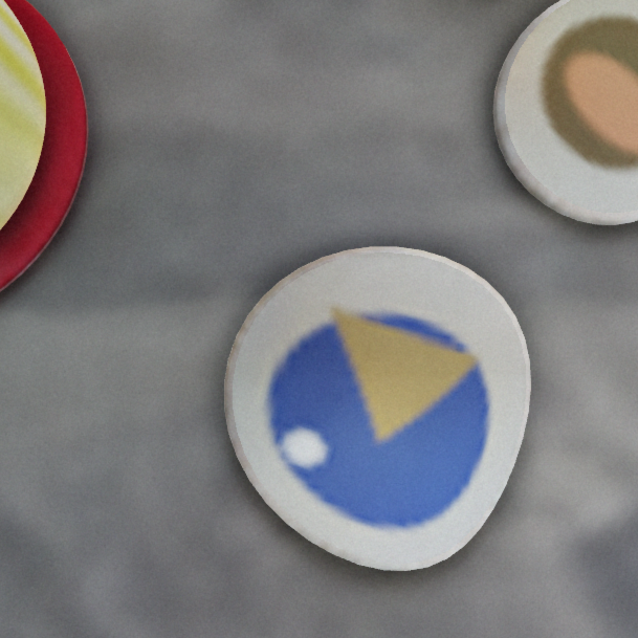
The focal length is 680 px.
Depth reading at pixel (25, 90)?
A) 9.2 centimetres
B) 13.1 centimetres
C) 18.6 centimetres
B
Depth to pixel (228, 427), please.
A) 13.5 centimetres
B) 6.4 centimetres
A
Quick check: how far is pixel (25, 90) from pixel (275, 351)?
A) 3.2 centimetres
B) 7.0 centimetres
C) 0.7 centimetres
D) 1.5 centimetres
B
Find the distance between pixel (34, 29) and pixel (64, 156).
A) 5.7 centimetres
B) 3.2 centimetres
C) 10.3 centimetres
B
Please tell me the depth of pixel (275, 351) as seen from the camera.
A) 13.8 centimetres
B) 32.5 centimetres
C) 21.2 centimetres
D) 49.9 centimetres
A
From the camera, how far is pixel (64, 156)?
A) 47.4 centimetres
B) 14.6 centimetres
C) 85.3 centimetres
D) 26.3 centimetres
B
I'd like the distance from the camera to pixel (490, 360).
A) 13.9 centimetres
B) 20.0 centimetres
A
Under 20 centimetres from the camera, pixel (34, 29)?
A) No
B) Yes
B
